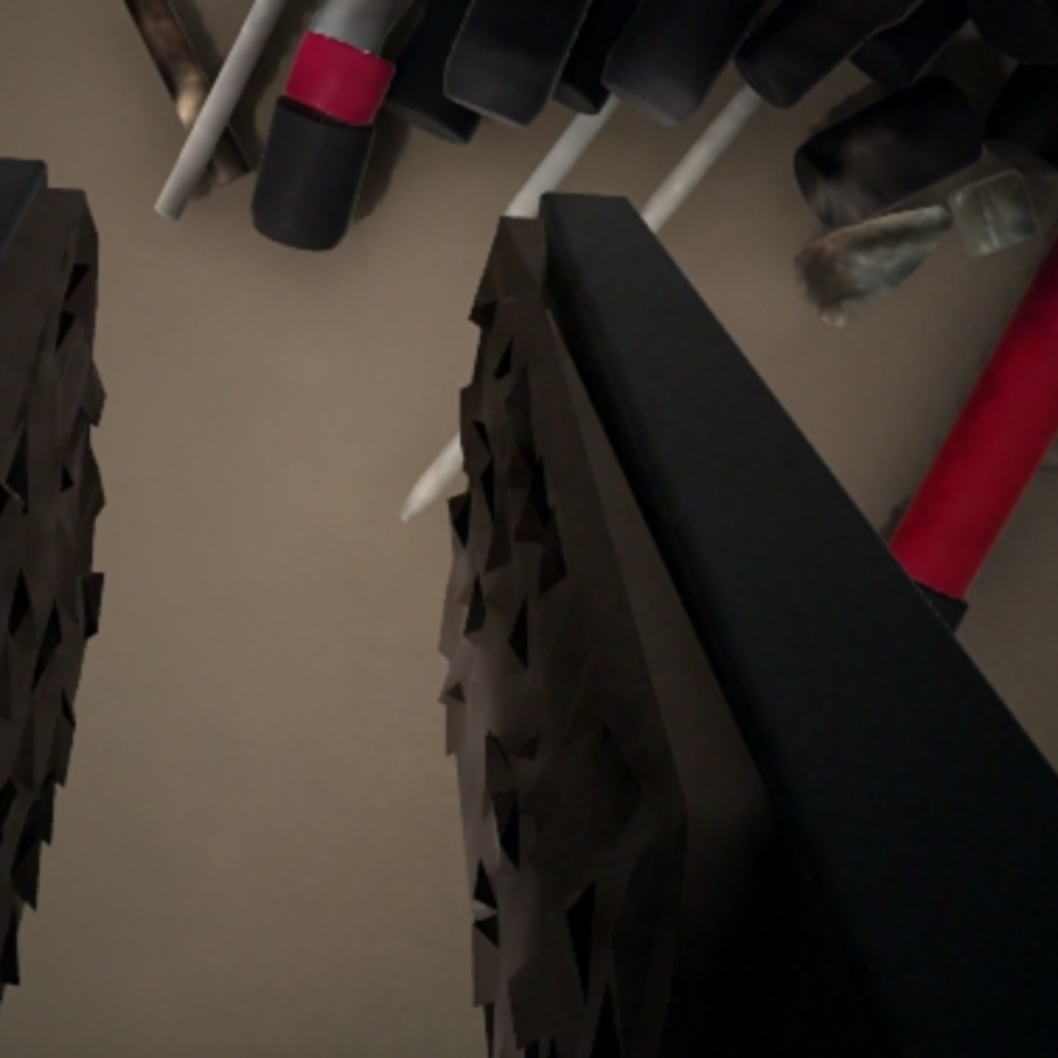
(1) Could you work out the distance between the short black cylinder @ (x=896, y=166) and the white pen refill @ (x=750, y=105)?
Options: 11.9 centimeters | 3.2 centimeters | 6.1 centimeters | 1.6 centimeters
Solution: 1.6 centimeters
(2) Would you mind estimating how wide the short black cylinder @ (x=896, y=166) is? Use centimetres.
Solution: 1.1 centimeters
